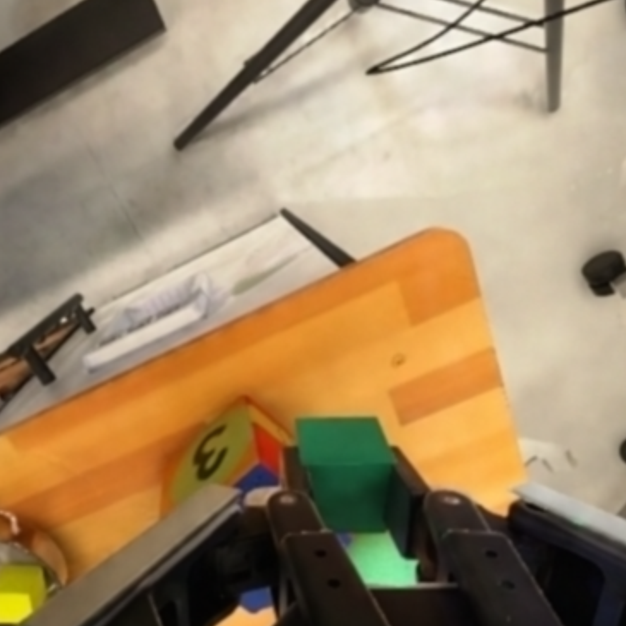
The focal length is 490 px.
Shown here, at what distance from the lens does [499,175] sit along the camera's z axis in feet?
2.908

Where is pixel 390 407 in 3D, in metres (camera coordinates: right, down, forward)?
(0.045, 0.065, 0.308)

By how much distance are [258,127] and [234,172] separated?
0.070m

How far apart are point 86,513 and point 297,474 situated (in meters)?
0.235

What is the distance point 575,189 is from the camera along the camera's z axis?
91.4 centimetres

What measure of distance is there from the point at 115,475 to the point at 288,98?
2.153ft

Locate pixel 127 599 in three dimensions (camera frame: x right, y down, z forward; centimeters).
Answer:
(-3.3, 5.1, 7.3)

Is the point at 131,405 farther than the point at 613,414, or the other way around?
the point at 613,414

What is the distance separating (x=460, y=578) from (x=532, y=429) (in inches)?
41.18

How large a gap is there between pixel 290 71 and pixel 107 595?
32.04 inches

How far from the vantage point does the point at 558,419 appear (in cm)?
103.1

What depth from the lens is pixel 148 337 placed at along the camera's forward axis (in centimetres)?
38.5

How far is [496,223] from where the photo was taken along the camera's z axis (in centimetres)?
90.5

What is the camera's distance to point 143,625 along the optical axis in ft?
0.220

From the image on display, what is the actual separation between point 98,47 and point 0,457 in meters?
0.618

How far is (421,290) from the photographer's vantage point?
0.957 feet

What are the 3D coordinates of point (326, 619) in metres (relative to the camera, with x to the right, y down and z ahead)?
(0.002, 0.049, 0.068)

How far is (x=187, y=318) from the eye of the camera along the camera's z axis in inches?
15.26

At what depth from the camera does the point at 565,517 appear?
108 mm
